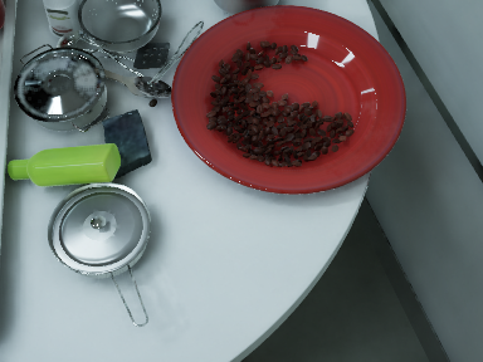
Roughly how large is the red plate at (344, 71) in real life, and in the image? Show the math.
Physical size ≈ 25.9 cm
Edge pixels: (171, 99), (405, 99)
Apparent size = 405 - 171 = 234 px
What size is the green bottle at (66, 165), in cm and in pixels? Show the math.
Physical size ≈ 11.8 cm
Edge pixels: (7, 171), (120, 161)
Apparent size = √((120 - 7)² + (171 - 161)²) = 113 px
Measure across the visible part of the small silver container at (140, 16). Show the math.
Physical size ≈ 8.7 cm
Edge pixels: (81, 27), (158, 27)
Apparent size = 158 - 81 = 77 px
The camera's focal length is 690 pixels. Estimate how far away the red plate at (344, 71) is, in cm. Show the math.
Depth = focal length × physical size / apparent size = 690 × 25.9 / 234 = 76.4 cm
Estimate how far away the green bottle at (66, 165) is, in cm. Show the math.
Depth = focal length × physical size / apparent size = 690 × 11.8 / 113 = 72.1 cm
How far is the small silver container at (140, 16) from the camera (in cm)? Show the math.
Depth = focal length × physical size / apparent size = 690 × 8.7 / 77 = 78.0 cm
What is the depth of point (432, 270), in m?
1.225
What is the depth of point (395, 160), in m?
1.232
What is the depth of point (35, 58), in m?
0.764
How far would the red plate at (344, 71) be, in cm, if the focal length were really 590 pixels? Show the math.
Depth = focal length × physical size / apparent size = 590 × 25.9 / 234 = 65.3 cm
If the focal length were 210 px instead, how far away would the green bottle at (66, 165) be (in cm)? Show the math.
Depth = focal length × physical size / apparent size = 210 × 11.8 / 113 = 21.9 cm
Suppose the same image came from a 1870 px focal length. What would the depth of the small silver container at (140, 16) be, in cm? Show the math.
Depth = focal length × physical size / apparent size = 1870 × 8.7 / 77 = 211.3 cm
